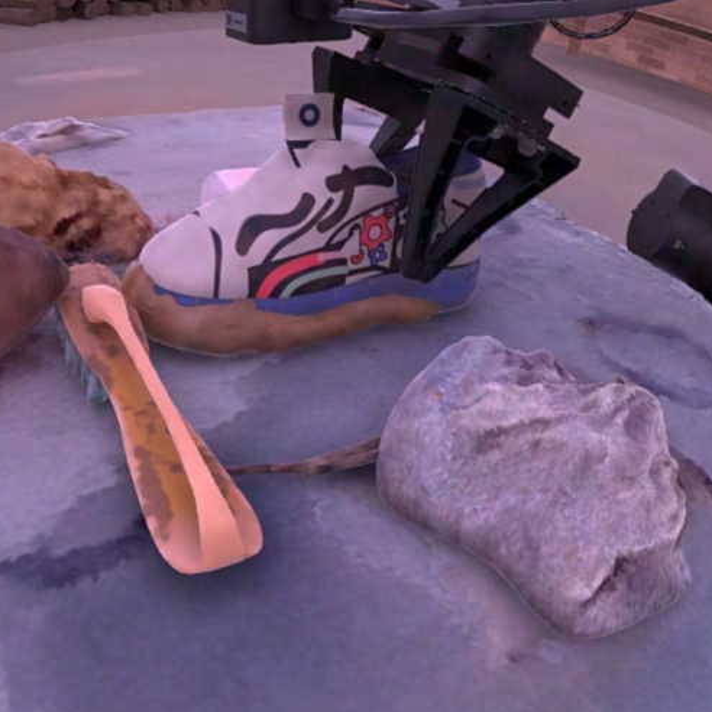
The extra depth of the spot at pixel (x=213, y=259) over the spot at pixel (x=284, y=547) is 8.0 centimetres.
The z-distance from the camera to the spot at pixel (x=329, y=508) is 23.3 centimetres.
Between the wooden scrub brush seen at (x=104, y=332) and the spot at pixel (x=634, y=521), the one more in the foreground is the spot at pixel (x=634, y=521).
